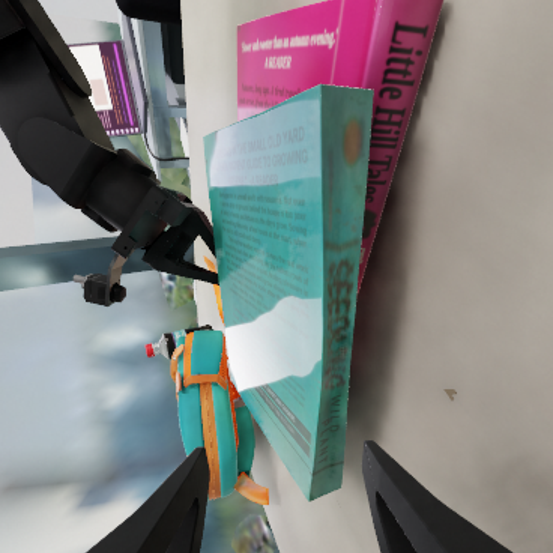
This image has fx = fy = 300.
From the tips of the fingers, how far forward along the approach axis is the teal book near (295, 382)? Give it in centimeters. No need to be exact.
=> around 9 cm
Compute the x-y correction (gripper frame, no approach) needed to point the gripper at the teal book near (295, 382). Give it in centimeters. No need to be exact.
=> 1 cm to the right, 3 cm down
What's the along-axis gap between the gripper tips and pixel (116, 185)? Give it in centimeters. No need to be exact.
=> around 20 cm
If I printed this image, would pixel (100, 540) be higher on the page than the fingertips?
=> no
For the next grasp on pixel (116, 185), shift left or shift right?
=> left
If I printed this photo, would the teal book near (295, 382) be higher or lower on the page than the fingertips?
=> higher
